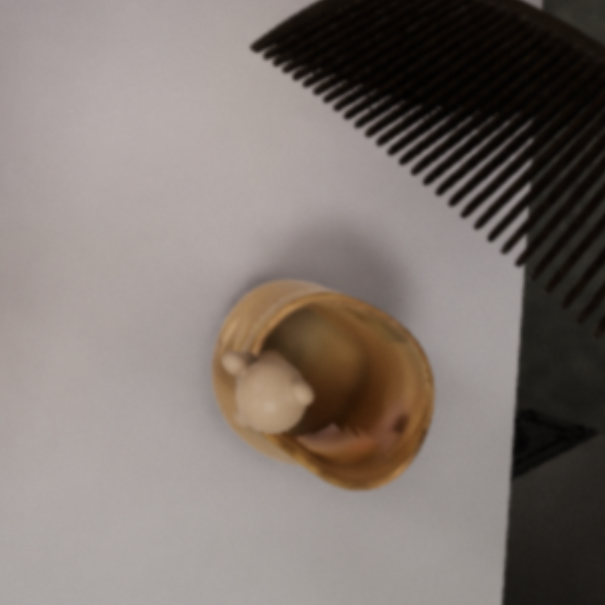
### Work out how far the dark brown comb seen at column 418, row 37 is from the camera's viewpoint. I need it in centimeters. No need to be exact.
Roughly 11 centimeters from the viewpoint.

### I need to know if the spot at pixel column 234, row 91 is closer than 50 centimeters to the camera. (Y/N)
Y.

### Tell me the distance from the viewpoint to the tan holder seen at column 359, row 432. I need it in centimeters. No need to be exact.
31 centimeters from the camera.

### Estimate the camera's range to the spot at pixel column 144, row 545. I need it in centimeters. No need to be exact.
Approximately 32 centimeters.

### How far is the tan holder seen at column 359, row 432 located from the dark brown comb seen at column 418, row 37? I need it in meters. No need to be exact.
Best guess: 0.22 meters.

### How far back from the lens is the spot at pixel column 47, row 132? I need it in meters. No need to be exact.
Roughly 0.31 meters from the viewpoint.

